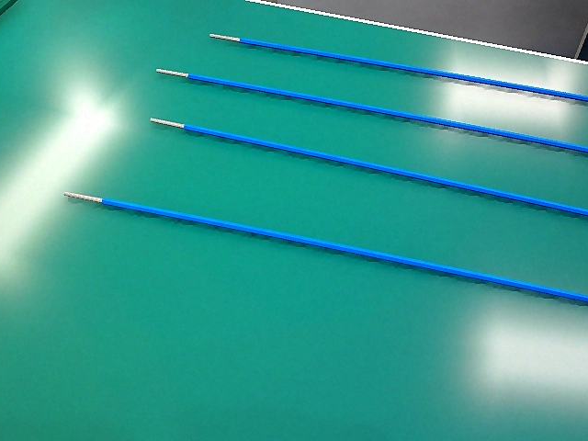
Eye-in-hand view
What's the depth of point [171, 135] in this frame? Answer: 180 millimeters
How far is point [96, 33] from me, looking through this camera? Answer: 212 millimeters
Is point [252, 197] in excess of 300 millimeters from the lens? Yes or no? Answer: No
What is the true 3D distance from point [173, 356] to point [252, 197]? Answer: 47 millimeters
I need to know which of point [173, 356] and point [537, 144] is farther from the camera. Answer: Point [537, 144]
